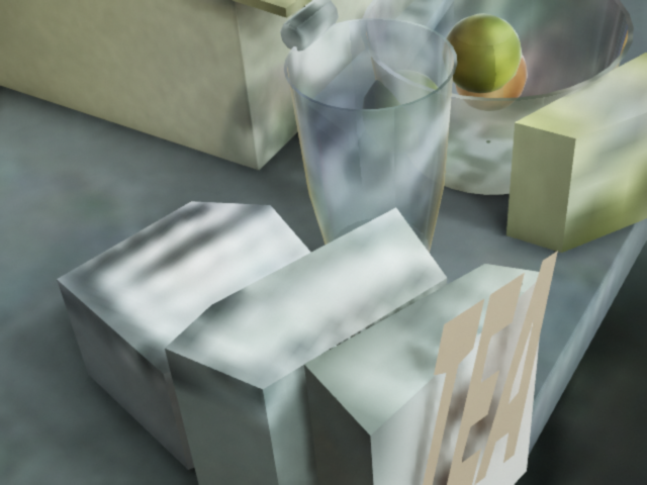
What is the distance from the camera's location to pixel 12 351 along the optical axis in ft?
1.622

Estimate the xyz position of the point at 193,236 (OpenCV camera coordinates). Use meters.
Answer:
(-0.056, -0.002, 0.454)

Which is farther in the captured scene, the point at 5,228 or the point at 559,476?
the point at 559,476

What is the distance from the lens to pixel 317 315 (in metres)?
0.357

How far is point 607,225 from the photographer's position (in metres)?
0.521

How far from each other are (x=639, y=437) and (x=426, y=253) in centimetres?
30.8

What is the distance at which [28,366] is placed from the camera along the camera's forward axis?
48.6 cm

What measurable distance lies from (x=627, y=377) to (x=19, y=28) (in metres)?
0.427

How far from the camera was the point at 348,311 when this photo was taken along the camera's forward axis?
35.7 centimetres

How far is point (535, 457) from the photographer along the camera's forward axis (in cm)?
61.6

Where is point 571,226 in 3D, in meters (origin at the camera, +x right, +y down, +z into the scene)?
(0.120, -0.008, 0.508)

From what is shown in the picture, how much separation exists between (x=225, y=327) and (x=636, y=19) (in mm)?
433

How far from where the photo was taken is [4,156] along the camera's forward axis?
24.13 inches

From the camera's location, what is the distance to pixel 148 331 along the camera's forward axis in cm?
41.3

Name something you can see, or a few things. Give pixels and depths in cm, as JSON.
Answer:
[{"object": "white box", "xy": [410, 358], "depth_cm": 32.6}, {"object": "clear container", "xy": [358, 147], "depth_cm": 44.1}]

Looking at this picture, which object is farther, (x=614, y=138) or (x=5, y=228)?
(x=5, y=228)

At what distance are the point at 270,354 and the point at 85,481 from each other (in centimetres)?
13.7
